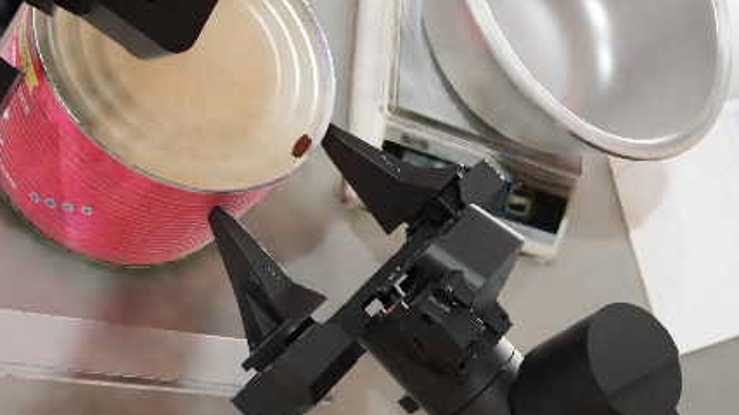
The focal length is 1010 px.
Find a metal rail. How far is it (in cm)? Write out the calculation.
Location: (146, 350)
Endpoints: (66, 381), (74, 318)
Size in pixels = √((74 - 66)² + (381 - 318)²) = 64 px
Actual size ≈ 3.4 cm
Depth = focal length · actual size / size in pixels = 1010 · 3.4 / 64 = 53.7 cm
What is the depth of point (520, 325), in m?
0.737
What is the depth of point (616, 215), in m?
0.829
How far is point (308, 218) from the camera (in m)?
0.653
